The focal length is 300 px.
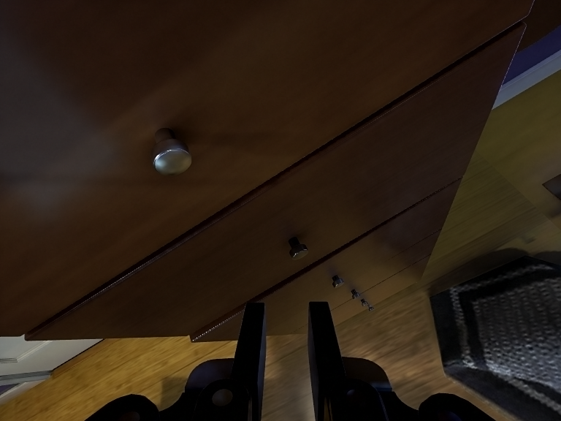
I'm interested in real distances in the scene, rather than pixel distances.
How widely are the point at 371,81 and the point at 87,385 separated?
1692 millimetres

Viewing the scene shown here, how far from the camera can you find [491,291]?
2.914 feet

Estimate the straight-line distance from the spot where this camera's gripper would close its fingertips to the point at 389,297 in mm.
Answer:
1002

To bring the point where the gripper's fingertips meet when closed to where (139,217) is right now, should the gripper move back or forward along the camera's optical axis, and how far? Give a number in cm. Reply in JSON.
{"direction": "forward", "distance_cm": 3.6}

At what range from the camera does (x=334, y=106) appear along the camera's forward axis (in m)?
0.143

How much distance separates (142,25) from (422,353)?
3.560 ft

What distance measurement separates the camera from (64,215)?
12.9 centimetres

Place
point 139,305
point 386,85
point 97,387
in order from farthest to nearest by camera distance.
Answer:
point 97,387 > point 139,305 > point 386,85

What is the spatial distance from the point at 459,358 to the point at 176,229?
995mm

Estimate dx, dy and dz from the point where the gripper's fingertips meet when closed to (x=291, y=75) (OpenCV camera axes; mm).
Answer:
(2, -99, 6)

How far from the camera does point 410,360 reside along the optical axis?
924 millimetres

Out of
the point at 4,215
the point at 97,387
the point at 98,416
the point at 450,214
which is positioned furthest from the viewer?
the point at 97,387

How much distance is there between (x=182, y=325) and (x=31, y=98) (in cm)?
26.8

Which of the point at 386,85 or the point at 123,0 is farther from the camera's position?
the point at 386,85

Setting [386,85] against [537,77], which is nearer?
[386,85]

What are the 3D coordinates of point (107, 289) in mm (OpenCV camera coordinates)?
(-110, 50, 188)

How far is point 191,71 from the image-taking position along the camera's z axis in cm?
10.1

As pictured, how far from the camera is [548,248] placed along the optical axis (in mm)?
903

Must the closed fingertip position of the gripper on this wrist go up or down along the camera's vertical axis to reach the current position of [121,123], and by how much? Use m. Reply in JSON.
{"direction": "up", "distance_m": 0.075}

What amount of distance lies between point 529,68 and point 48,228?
54.96 inches

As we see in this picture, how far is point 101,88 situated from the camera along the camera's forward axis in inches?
3.69

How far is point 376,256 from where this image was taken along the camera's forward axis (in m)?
0.412

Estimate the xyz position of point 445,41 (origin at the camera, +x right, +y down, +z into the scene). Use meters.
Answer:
(0.078, -0.080, 0.139)

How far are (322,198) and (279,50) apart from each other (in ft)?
0.389

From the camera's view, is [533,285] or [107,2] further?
[533,285]

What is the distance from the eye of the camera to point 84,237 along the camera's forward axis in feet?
0.473

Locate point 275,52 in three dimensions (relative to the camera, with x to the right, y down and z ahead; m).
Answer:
(-0.002, -0.058, 0.109)
